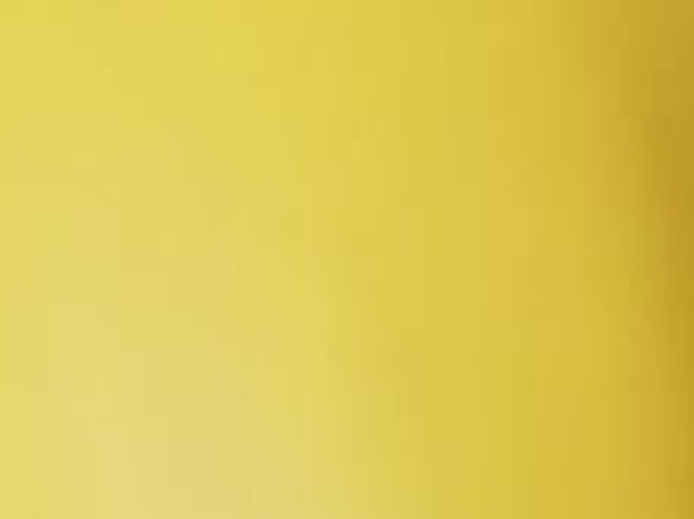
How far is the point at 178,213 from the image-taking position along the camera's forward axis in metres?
0.050

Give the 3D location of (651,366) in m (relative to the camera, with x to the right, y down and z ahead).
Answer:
(0.007, 0.002, 0.050)

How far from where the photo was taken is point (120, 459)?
5.0 cm

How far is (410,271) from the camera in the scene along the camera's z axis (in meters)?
0.050

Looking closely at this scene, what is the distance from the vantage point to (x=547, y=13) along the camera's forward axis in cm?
5.1

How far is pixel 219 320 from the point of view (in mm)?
50

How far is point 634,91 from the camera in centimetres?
5.2

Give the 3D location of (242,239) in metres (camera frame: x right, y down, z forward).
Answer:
(-0.002, 0.000, 0.050)

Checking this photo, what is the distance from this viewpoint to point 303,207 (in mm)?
50

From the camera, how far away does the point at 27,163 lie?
0.051 m

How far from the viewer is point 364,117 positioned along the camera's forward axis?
0.050m

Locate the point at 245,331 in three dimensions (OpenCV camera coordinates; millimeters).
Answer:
(-2, 2, 50)
